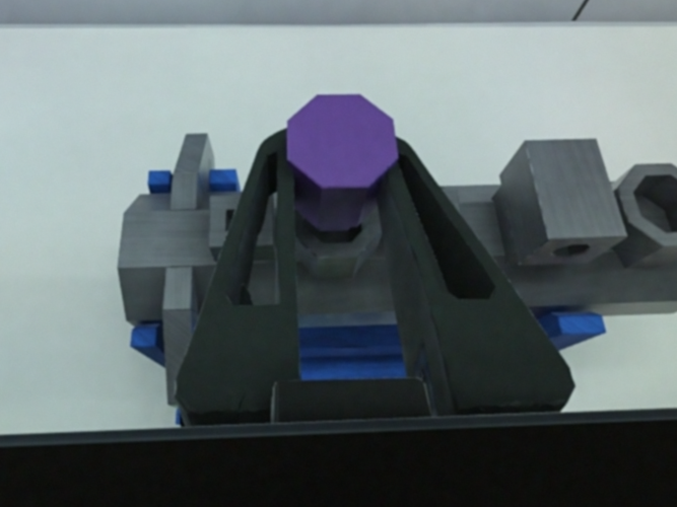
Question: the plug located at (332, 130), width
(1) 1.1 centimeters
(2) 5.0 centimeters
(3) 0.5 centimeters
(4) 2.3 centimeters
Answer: 4

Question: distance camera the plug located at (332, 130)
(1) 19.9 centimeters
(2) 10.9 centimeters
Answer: 2

